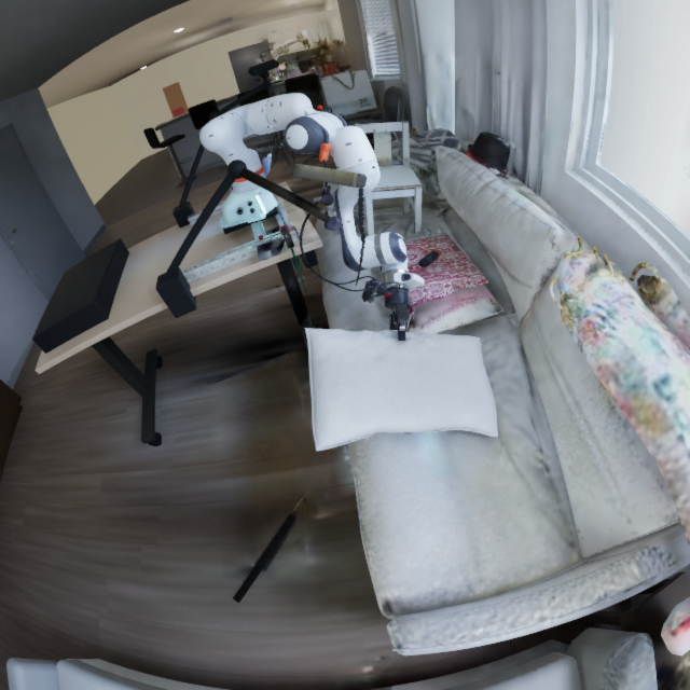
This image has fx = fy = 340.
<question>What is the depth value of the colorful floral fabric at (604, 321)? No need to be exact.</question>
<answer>0.62 metres</answer>
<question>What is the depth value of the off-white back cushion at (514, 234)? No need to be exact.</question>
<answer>1.00 metres</answer>
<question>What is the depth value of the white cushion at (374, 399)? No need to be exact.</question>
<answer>0.84 metres</answer>
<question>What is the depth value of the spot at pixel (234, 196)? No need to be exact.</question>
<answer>1.05 metres</answer>
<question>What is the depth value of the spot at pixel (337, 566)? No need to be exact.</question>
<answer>1.05 metres</answer>
